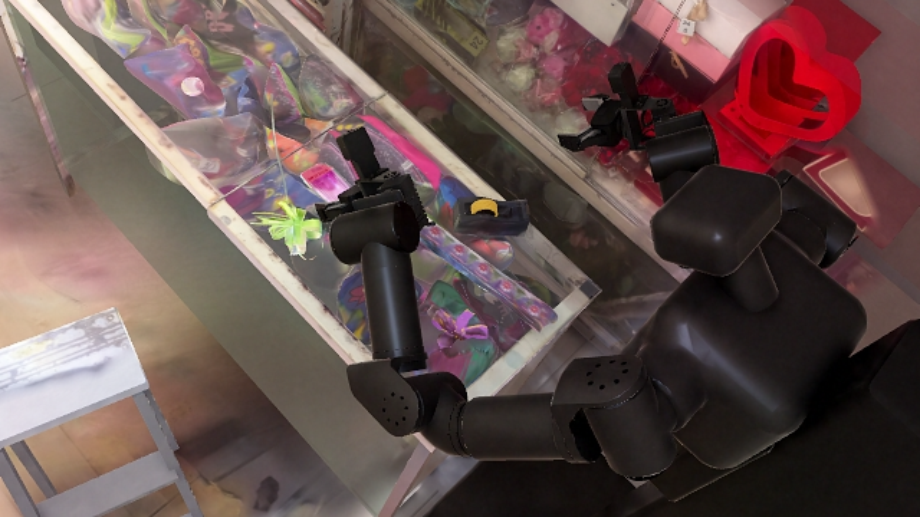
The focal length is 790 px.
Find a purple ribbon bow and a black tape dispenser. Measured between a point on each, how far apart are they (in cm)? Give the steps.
Purple ribbon bow: pixel (480, 332), depth: about 138.0 cm
Black tape dispenser: pixel (506, 223), depth: about 151.2 cm
Gap across the image: about 20.3 cm
Depth gap = 151.2 - 138.0 = 13.2 cm
Total distance = sqrt(gap across the image^2 + depth gap^2) = sqrt(20.3^2 + 13.2^2) = 24.2 cm
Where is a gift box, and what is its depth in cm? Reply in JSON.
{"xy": [707, 56], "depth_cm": 175.0}
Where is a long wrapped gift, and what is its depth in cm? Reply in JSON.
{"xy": [449, 253], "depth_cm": 148.3}
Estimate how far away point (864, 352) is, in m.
0.99
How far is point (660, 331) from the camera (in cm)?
98.9
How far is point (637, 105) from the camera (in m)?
1.45
